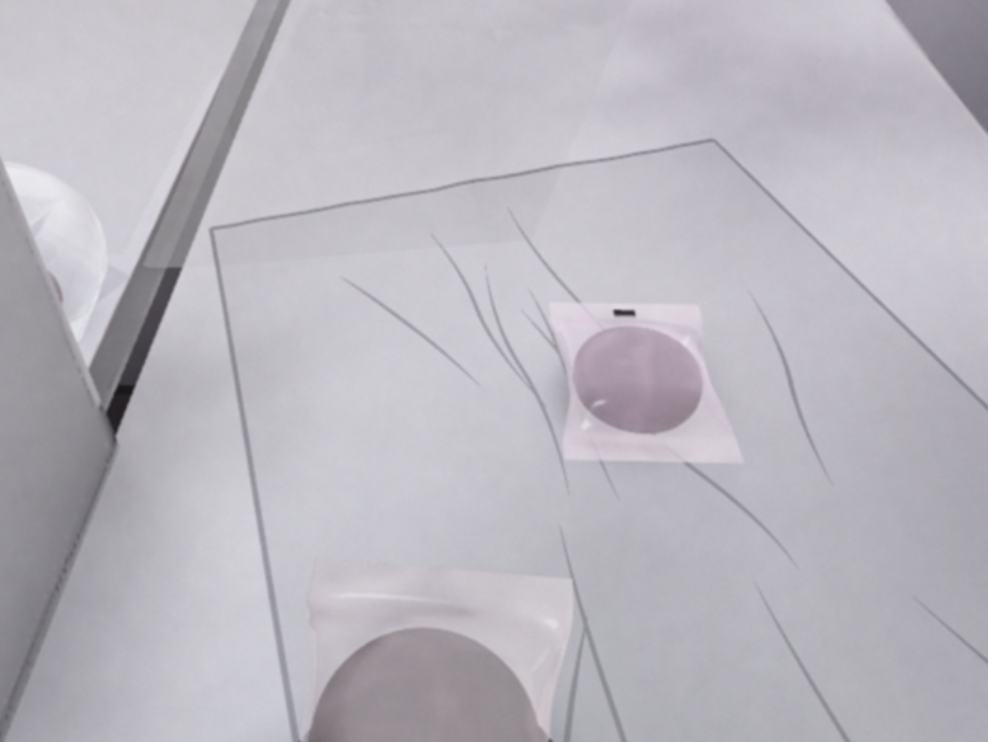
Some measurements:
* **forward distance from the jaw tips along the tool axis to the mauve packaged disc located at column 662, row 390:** 13 cm
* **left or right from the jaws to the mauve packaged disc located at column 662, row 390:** right
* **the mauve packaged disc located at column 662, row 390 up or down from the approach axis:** up
